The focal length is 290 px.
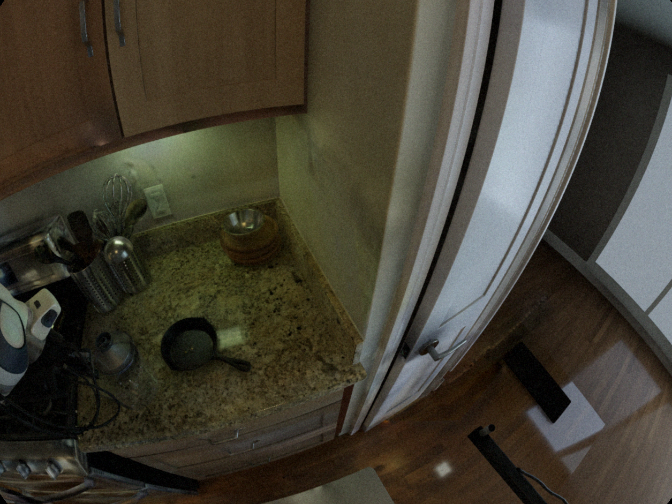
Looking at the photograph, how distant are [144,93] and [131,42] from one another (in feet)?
0.33

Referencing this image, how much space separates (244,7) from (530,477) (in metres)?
0.80

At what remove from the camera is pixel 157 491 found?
0.63m

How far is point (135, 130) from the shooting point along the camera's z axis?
398mm

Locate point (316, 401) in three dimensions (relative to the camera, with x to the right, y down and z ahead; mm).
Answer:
(-50, 385, 667)

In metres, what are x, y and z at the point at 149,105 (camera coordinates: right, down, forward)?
(-0.328, -0.256, 0.385)

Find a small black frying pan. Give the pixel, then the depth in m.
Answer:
[187,344], 0.645 m

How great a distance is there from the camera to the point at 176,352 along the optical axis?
0.62m

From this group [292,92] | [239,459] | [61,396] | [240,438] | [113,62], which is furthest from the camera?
[239,459]

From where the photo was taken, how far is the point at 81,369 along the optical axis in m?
0.35

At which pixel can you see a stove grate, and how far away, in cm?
[80, 313], 64.2 cm

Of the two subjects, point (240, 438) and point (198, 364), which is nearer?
point (198, 364)

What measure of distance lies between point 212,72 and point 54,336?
1.749ft

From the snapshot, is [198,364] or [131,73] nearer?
[131,73]

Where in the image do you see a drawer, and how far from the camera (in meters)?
[295, 444], 0.971 meters

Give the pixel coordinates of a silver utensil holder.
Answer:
[102, 307]

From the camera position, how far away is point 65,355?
30.7 cm

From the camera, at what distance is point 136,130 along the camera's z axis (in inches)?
15.68

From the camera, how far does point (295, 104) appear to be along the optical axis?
51.3cm

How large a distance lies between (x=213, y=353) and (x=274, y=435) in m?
0.39

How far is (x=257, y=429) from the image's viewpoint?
0.67 m
